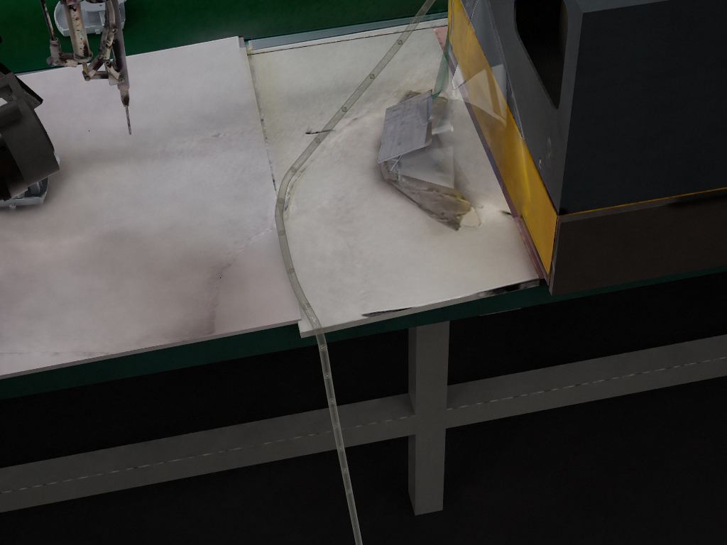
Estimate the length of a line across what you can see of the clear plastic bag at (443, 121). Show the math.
Actual span ≈ 17.7 cm
Edge pixels: (437, 215), (451, 18)
Apparent span = √((451 − 437)² + (215 − 18)²) = 197 px
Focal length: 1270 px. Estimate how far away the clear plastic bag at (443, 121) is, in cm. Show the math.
Distance from the camera = focal length × actual span ÷ apparent span = 1270 × 17.7 ÷ 197 = 114.1 cm
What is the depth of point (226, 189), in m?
1.138
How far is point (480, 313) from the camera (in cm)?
107.8
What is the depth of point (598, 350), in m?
1.978
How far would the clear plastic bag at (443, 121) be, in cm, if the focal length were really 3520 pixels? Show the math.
Distance from the camera = focal length × actual span ÷ apparent span = 3520 × 17.7 ÷ 197 = 316.3 cm
